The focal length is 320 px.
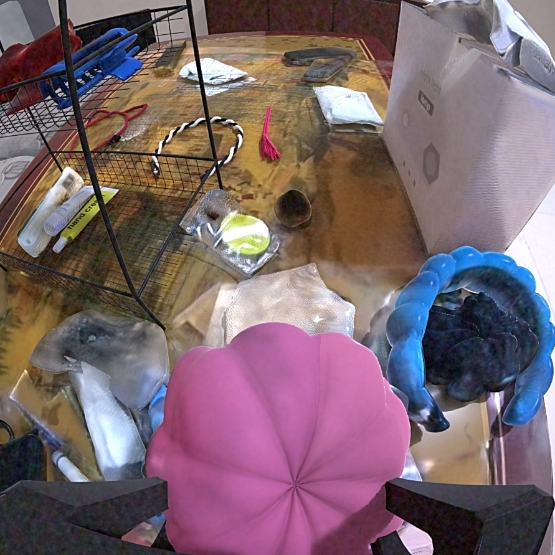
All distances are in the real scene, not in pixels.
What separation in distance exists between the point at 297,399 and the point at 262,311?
0.678 ft

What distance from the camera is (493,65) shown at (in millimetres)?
156

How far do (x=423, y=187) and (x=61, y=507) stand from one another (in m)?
0.37

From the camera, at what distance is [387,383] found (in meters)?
0.11

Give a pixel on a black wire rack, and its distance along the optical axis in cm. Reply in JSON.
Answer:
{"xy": [103, 210], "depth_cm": 17.1}

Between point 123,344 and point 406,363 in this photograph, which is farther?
point 123,344

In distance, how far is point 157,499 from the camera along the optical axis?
70 mm

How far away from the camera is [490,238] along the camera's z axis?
0.29 metres

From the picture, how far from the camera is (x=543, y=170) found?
0.20m

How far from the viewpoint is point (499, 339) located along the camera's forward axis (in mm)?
219

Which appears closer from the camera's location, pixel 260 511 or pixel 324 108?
pixel 260 511

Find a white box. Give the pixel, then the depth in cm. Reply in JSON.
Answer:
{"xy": [504, 111], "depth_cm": 16.8}

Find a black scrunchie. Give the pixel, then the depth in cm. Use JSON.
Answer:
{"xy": [457, 357], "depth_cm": 21.8}

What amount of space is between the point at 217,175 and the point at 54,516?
340 millimetres

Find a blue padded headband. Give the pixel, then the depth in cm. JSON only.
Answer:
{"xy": [512, 281], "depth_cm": 24.4}

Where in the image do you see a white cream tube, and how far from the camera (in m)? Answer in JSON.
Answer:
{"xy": [73, 203], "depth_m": 0.328}

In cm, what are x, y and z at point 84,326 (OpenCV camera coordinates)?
(-17.5, 4.6, 25.1)

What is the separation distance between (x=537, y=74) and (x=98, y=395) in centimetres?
42.2

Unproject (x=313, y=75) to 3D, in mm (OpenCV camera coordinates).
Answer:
(72, -406, 549)

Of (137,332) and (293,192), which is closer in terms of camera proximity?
(137,332)

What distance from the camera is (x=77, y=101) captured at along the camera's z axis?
12.3cm

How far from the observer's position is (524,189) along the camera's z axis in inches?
8.94
